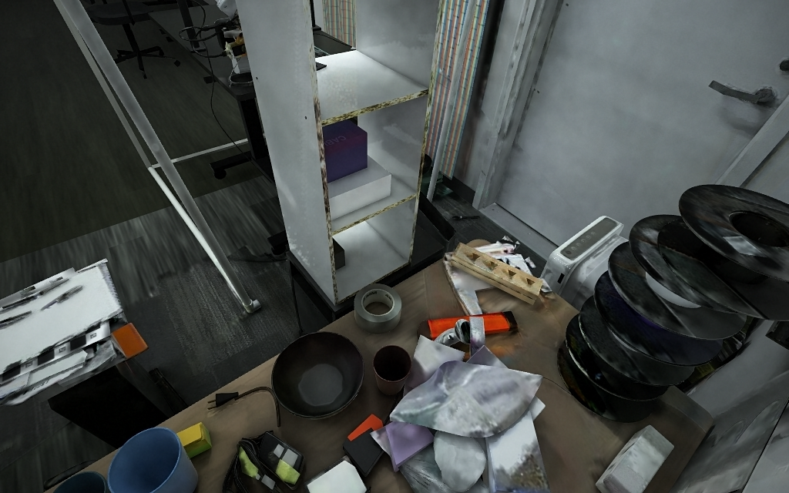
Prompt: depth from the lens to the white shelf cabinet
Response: Approximately 69.6 cm.

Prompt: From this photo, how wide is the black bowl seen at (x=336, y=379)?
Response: Approximately 17.1 cm.

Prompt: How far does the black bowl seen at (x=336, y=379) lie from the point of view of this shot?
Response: Approximately 74.7 cm.

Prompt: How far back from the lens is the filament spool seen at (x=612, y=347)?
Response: Approximately 67.4 cm.

